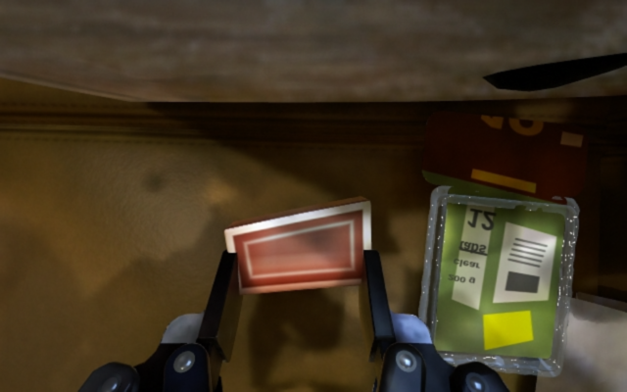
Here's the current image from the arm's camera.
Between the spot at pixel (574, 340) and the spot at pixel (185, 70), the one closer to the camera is the spot at pixel (185, 70).
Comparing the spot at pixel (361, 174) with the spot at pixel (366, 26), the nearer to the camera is the spot at pixel (366, 26).
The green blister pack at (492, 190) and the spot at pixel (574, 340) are 103 mm apart.
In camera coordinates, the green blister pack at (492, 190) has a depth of 158 mm.
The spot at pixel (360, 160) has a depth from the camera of 182 mm.
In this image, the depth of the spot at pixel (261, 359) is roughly 163 mm.
